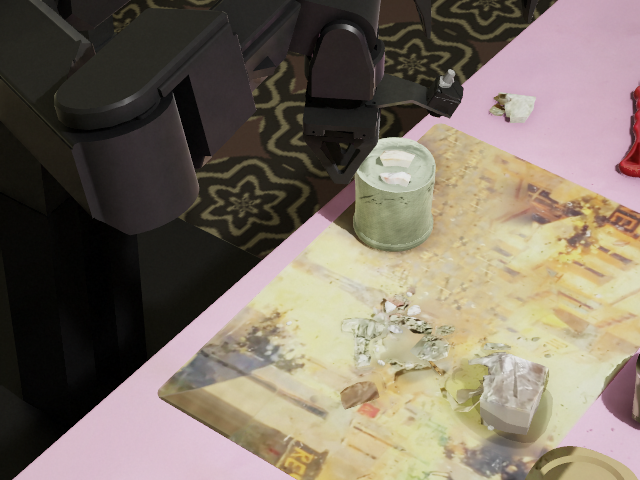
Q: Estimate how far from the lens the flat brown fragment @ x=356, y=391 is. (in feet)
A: Relative to the camera, the flat brown fragment @ x=356, y=391 sits at a depth of 6.1 ft.
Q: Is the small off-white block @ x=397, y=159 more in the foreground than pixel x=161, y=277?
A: Yes
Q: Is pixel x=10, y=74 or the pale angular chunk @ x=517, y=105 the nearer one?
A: Measured from the camera, the closer of pixel x=10, y=74 and the pale angular chunk @ x=517, y=105 is pixel x=10, y=74.
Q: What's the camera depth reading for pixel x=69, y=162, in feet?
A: Pixel x=69, y=162 appears at a camera distance of 5.1 ft.
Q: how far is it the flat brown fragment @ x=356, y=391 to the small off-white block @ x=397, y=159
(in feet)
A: The actual distance between the flat brown fragment @ x=356, y=391 and the small off-white block @ x=397, y=159 is close to 0.8 ft.
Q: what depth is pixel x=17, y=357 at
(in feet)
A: The distance between the lens and pixel x=17, y=357 is 8.1 ft.
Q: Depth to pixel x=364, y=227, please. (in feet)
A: The depth at pixel x=364, y=227 is 6.6 ft.
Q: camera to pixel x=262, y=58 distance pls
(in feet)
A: The depth at pixel x=262, y=58 is 5.6 ft.
